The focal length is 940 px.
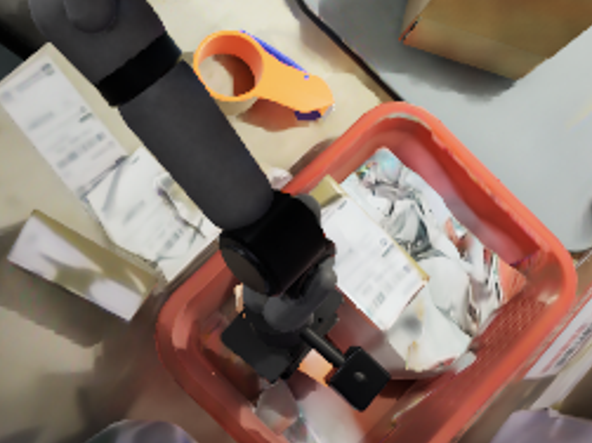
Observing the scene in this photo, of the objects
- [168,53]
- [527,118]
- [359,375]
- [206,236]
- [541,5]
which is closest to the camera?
[168,53]

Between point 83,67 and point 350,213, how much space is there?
36.0 cm

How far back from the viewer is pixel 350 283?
90.3 cm

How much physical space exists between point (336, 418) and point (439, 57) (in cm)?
42.8

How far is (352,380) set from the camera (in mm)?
803

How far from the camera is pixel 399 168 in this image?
104.7 cm

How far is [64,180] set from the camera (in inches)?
39.68

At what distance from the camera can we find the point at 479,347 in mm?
1010

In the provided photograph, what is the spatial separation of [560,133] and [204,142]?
0.589m

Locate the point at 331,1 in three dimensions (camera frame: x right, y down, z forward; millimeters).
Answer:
(41, -254, 1079)

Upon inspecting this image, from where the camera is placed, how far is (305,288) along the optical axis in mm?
740

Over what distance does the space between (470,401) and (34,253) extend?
0.460 metres

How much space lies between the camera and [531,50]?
3.353 ft

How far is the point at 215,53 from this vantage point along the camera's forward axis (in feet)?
3.497

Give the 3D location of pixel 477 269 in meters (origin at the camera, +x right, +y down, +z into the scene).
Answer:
(0.198, 0.053, 1.025)

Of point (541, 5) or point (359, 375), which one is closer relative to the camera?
point (359, 375)

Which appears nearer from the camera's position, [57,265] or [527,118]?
[57,265]
